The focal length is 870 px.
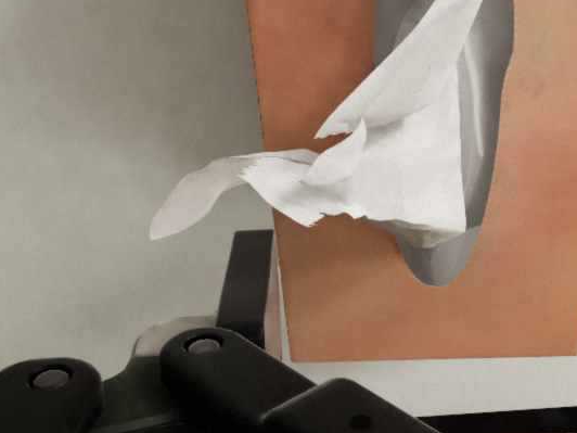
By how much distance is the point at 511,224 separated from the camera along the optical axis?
303 millimetres

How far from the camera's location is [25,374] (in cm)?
10.9

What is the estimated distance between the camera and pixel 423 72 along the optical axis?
20.7 cm

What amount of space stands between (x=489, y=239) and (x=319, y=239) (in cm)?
6.1

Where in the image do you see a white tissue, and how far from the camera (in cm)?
(337, 178), 19.1 cm

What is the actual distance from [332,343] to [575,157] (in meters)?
0.117

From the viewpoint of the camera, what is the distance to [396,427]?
0.088m

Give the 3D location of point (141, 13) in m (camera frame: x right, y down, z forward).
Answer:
(-0.065, -0.089, 0.406)

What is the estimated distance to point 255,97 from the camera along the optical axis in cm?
42.2

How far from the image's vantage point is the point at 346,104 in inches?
7.65

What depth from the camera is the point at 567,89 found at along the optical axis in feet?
0.907

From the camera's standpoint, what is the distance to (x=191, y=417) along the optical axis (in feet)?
0.359

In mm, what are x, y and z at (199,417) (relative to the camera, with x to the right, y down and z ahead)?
(-11, 26, 110)
